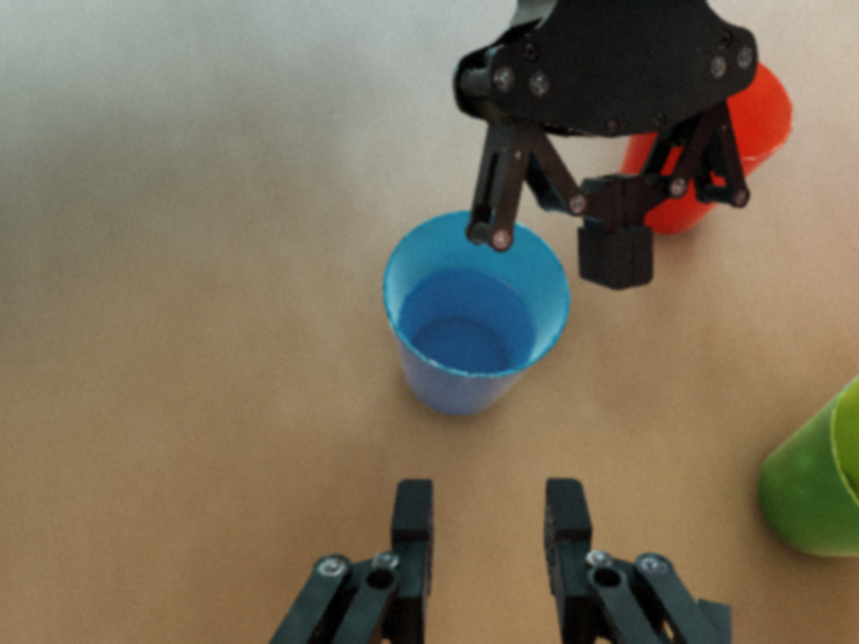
Prompt: how far ahead of the gripper tips is pixel [92, 129] along its axis
A) 18.0 cm
B) 26.6 cm
Response: B

Prompt: how far ahead of the gripper tips is the blue plastic cup at [514, 303] along its axis
A) 16.9 cm
B) 7.8 cm
C) 3.6 cm
Response: A

Prompt: how far ahead of the gripper tips is the green plastic cup at [838, 496] along its axis
A) 13.3 cm
B) 9.1 cm
C) 19.3 cm
D) 28.0 cm
Response: B

Prompt: how far ahead of the gripper tips is pixel [267, 274] along its axis
A) 21.1 cm
B) 46.2 cm
Response: A

